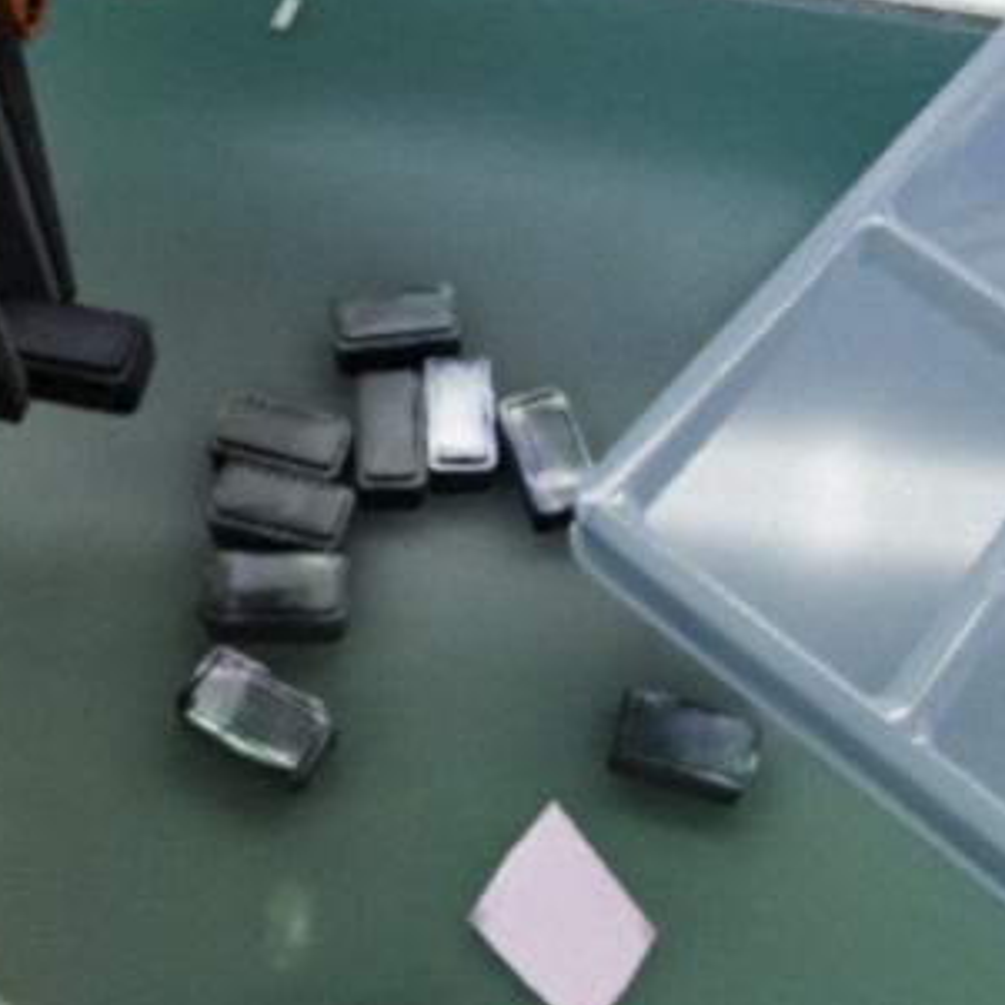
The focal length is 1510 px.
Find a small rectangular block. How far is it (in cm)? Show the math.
Position in the image: (262, 716)
Edge pixels: (190, 678), (323, 759)
Size in the image = sqrt((323 - 190)^2 + (759 - 678)^2) = 156 px
Real size ≈ 2.8 cm
Distance from the camera = focal length * real size / size in the image = 1510 * 2.8 / 156 = 27.1 cm
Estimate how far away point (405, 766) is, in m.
0.285
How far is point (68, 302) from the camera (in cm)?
26.7
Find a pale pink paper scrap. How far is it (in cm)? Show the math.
Position in the image: (575, 929)
Edge pixels: (506, 858), (629, 981)
Size in the image = sqrt((629 - 506)^2 + (981 - 858)^2) = 174 px
Real size ≈ 3.1 cm
Distance from the camera = focal length * real size / size in the image = 1510 * 3.1 / 174 = 26.9 cm
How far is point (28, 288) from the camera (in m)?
0.258
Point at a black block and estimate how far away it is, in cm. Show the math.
Position in the image: (85, 372)
Edge pixels: (62, 403), (81, 303)
Size in the image = sqrt((81 - 62)^2 + (403 - 303)^2) = 102 px
Real size ≈ 1.7 cm
Distance from the camera = focal length * real size / size in the image = 1510 * 1.7 / 102 = 25.2 cm
